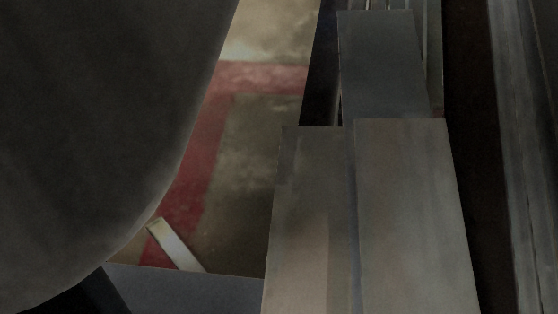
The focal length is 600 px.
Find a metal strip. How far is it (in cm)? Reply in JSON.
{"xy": [305, 275], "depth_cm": 25.8}
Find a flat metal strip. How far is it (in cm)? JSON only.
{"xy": [414, 213], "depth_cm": 27.3}
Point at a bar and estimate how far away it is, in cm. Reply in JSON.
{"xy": [529, 143], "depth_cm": 32.6}
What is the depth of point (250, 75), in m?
1.51
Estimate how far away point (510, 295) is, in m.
0.27
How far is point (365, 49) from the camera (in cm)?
35.1
